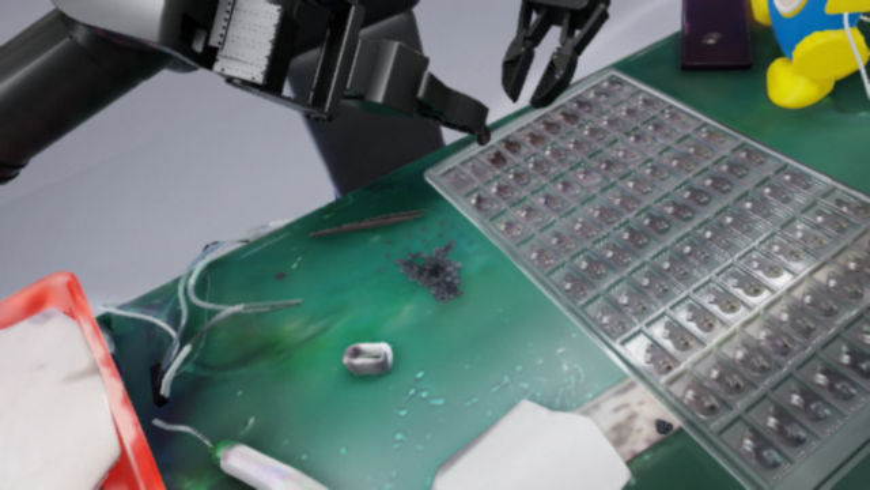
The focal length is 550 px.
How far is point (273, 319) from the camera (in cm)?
54.9
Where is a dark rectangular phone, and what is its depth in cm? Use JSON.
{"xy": [693, 27], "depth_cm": 71.7}
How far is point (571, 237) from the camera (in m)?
0.532
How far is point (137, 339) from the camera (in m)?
0.567
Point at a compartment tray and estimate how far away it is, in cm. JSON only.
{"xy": [684, 245], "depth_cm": 50.1}
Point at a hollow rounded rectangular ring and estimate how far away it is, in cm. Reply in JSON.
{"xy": [356, 364], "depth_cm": 47.2}
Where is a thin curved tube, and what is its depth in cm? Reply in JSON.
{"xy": [165, 385], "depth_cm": 49.8}
